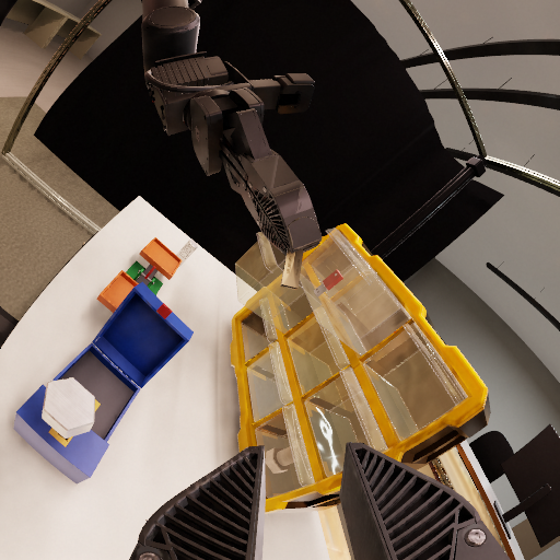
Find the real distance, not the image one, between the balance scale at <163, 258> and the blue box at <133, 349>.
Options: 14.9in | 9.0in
9.0in
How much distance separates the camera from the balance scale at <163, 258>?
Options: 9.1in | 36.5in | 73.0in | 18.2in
18.2in
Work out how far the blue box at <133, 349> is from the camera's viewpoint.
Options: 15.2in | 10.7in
10.7in
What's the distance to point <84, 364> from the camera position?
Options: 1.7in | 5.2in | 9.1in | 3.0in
9.1in
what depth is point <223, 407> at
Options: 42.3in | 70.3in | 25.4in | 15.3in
15.3in
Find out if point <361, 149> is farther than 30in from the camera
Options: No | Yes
Yes
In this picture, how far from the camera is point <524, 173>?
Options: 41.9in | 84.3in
41.9in
